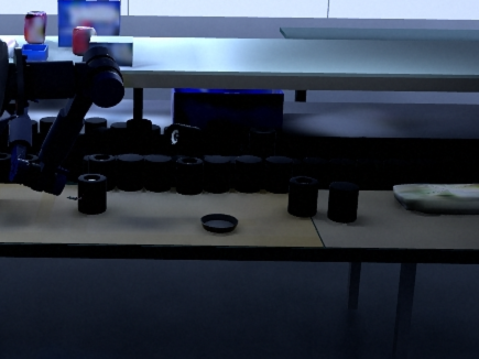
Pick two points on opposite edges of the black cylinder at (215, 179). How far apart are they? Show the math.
Actual span ≈ 12.7 cm
Edge pixels: (215, 193), (217, 155)
Apparent span = sqrt((217 - 215)^2 + (193 - 155)^2) = 38 px
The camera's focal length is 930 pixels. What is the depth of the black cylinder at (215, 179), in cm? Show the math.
Distance from the camera = focal length * actual span / apparent span = 930 * 12.7 / 38 = 310.8 cm
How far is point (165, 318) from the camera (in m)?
3.80
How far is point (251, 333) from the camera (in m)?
3.70
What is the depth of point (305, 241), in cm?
266.1
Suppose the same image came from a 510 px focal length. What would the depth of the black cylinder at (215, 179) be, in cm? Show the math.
Distance from the camera = focal length * actual span / apparent span = 510 * 12.7 / 38 = 170.4 cm
